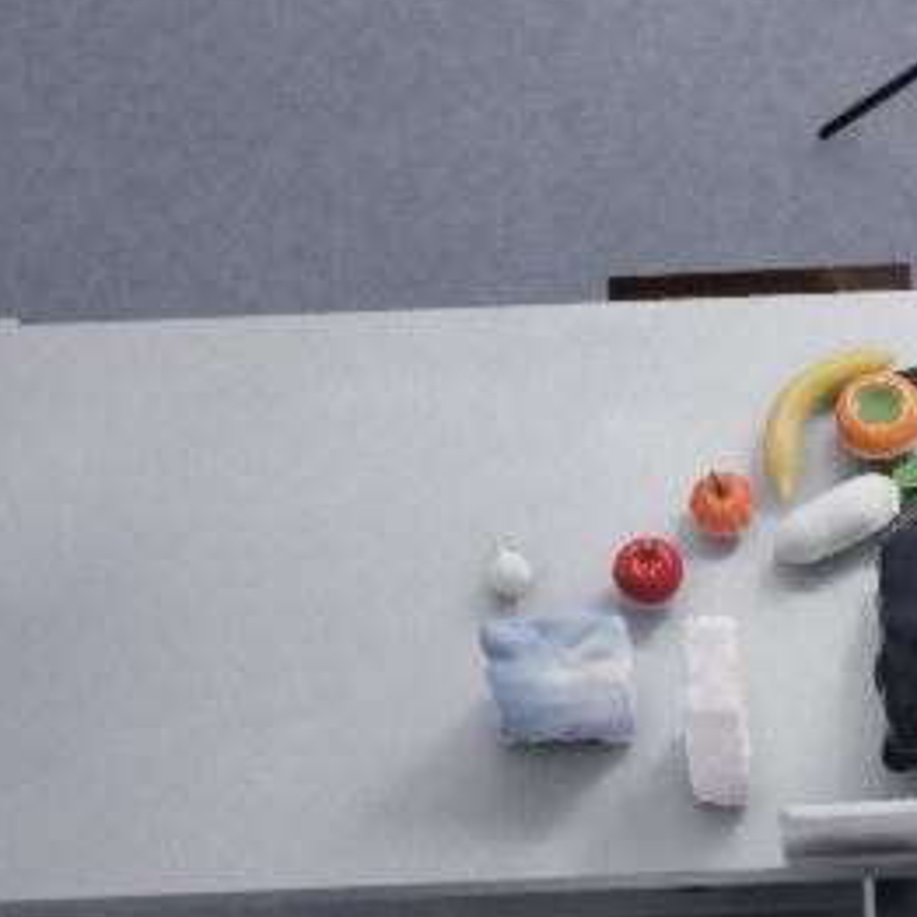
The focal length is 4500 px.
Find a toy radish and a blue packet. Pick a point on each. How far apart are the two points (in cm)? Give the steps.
Toy radish: at (820, 526), depth ≈ 412.1 cm
Blue packet: at (551, 673), depth ≈ 397.6 cm
Gap across the image ≈ 26.4 cm
Depth gap = 412.1 − 397.6 = 14.5 cm
Distance = √(gap across the image² + depth gap²) = √(26.4² + 14.5²) = 30.1 cm
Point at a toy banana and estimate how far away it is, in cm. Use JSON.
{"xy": [866, 362], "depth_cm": 422.9}
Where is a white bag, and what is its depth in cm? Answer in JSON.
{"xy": [715, 656], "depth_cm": 391.3}
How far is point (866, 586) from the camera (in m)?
4.15
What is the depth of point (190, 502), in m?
4.19
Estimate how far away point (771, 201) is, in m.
5.22
